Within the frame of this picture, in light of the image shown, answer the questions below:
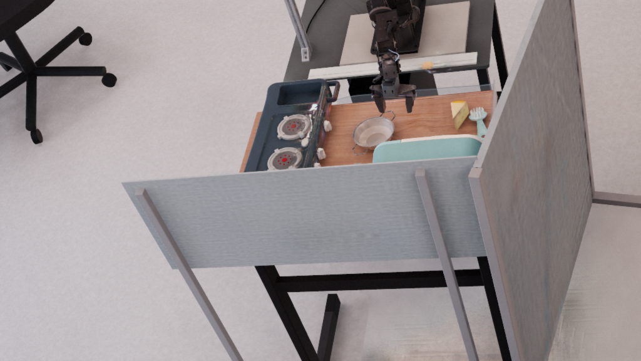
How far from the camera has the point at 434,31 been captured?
249.2cm

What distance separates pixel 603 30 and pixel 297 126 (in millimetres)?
1517

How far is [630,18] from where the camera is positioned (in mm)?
3368

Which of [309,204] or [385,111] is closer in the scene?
[309,204]

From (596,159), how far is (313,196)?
1.27 meters

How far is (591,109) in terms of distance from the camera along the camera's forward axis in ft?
10.22

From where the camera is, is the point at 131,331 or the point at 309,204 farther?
the point at 131,331

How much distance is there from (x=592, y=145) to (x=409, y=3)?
0.94 m

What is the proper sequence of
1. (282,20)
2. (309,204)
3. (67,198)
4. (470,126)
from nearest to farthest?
(309,204), (470,126), (67,198), (282,20)

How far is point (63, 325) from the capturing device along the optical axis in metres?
3.09

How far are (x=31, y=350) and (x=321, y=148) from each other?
52.12 inches

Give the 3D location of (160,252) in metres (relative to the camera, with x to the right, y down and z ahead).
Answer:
(-0.520, 0.233, 3.197)

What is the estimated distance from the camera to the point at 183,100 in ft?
12.24

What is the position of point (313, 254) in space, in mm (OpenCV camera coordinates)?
(-15, 163, 2174)

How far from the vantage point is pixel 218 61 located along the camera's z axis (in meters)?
3.84

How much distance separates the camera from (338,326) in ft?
9.17

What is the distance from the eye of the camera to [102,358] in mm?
2949
